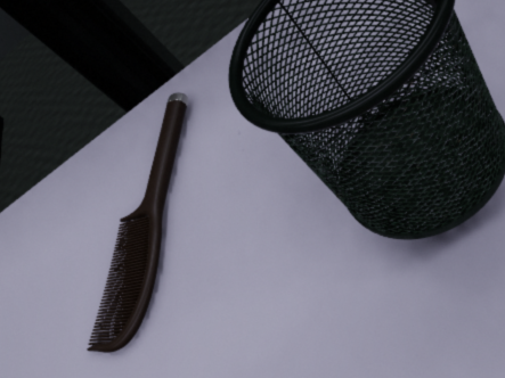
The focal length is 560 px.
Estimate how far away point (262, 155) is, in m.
0.393
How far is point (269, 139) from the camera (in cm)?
39.6
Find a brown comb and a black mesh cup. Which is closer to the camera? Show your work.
Brown comb: pixel (143, 227), depth ≈ 41.5 cm
Black mesh cup: pixel (422, 132), depth ≈ 27.9 cm
Compare the depths: 27.9 < 41.5
Closer: black mesh cup
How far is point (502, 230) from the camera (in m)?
0.277
